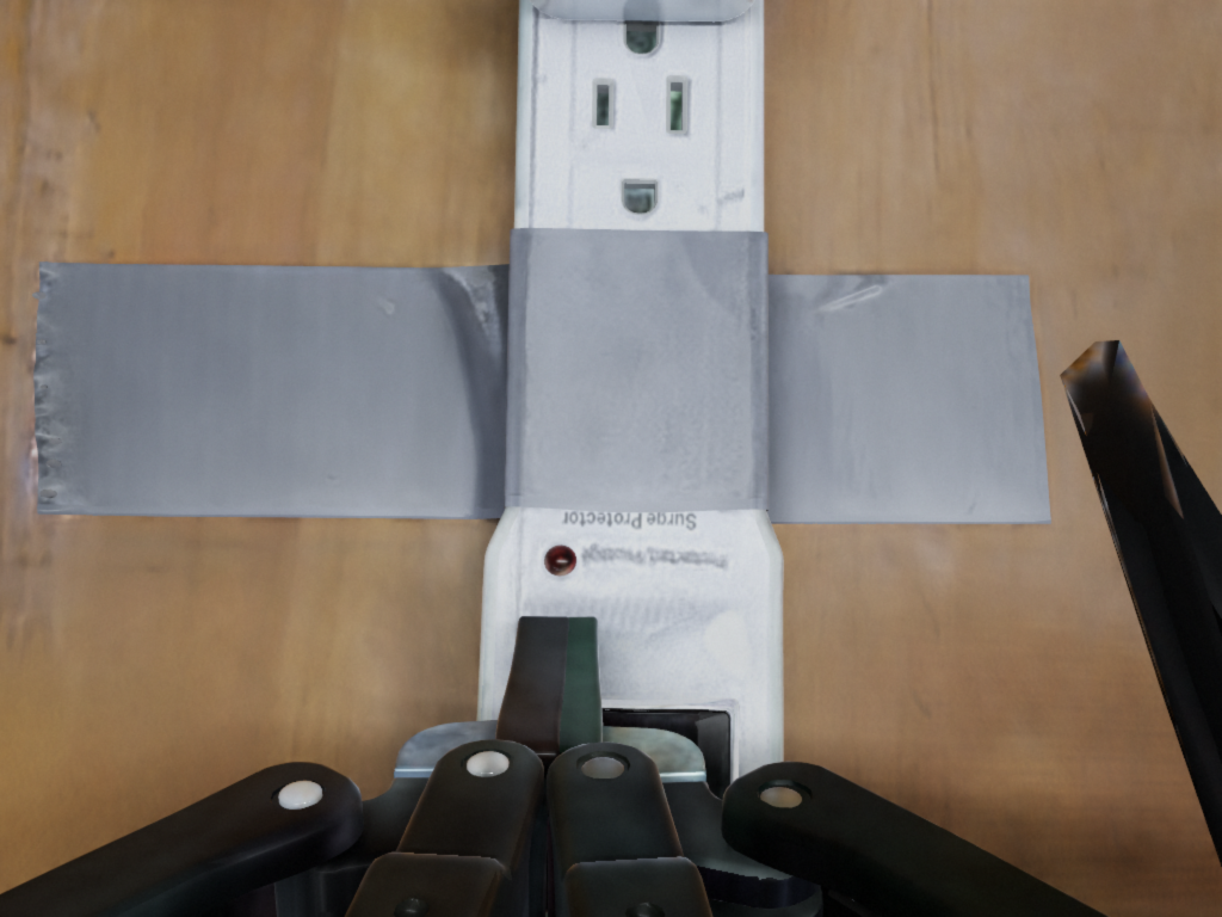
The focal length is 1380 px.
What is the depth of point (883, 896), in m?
0.13
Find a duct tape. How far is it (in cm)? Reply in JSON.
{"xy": [574, 324], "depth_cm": 23.1}
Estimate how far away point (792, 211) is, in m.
0.26
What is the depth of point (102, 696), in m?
0.25
